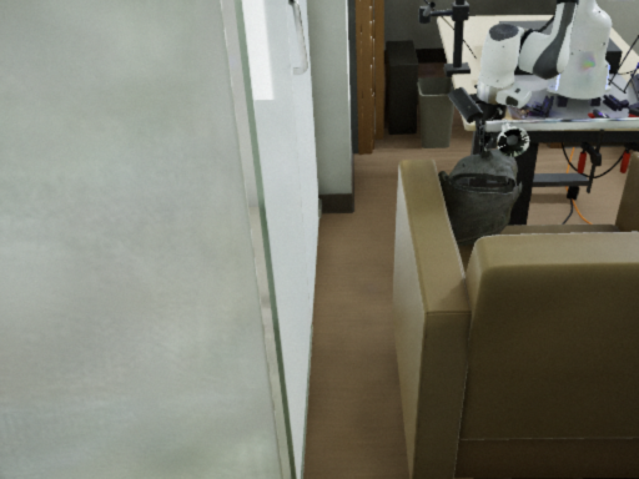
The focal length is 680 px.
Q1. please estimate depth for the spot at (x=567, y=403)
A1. 1.54 metres

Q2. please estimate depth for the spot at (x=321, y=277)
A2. 2.68 metres

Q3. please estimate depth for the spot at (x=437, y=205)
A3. 1.74 metres

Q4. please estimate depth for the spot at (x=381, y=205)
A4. 3.10 metres

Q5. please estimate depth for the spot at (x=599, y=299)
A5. 1.32 metres

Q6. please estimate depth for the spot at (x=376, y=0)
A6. 3.22 metres

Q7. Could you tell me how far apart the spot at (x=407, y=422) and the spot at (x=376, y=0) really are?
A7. 2.16 metres

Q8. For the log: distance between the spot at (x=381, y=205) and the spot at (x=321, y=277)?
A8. 0.59 metres

